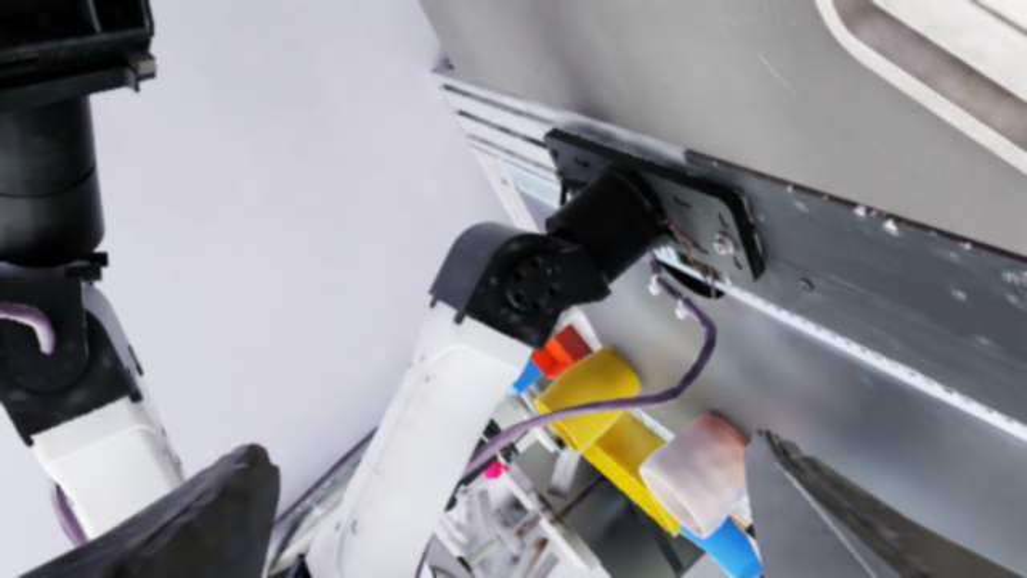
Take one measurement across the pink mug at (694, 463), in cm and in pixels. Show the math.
Actual size ≈ 8.4 cm
Opposite edges: (670, 440), (736, 505)
Size in pixels = √((736 - 670)² + (505 - 440)²) = 93 px
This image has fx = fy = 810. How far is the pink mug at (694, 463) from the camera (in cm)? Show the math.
Distance = focal length · actual size / size in pixels = 810 · 8.4 / 93 = 73.2 cm
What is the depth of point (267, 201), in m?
0.75
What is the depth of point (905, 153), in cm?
34.9
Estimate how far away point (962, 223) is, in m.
0.35
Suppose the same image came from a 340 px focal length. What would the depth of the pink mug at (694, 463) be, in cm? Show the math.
Distance = focal length · actual size / size in pixels = 340 · 8.4 / 93 = 30.7 cm
